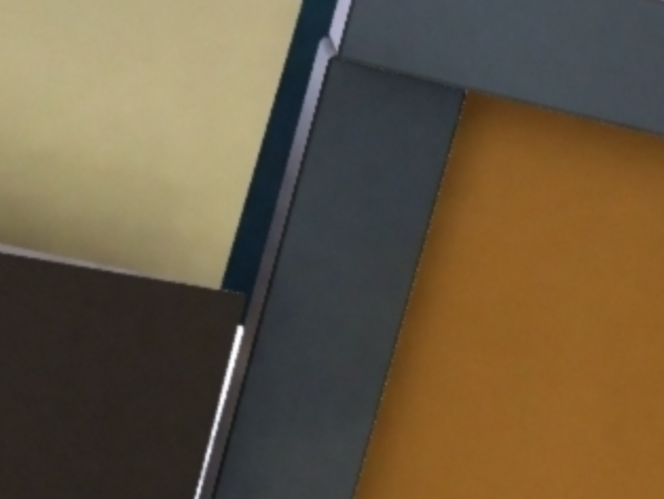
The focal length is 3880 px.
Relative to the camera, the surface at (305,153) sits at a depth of 823 mm.
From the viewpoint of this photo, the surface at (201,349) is 774 mm away.
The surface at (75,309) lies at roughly 763 mm from the camera.
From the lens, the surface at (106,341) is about 766 mm away.
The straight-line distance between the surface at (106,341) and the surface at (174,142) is 69 mm.
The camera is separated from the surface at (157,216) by 825 mm.
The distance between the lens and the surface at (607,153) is 836 mm.
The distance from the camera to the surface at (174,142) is 821 mm.
